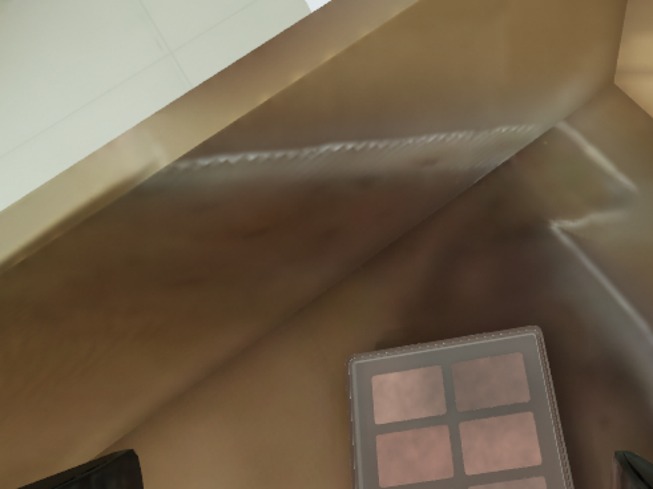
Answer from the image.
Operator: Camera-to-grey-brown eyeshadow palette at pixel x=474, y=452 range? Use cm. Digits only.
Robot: 13.5
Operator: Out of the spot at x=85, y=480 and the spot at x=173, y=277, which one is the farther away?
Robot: spot at x=173, y=277
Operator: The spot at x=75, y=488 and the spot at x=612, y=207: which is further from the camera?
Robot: spot at x=612, y=207
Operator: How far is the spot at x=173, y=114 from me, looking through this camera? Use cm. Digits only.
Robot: 11.3
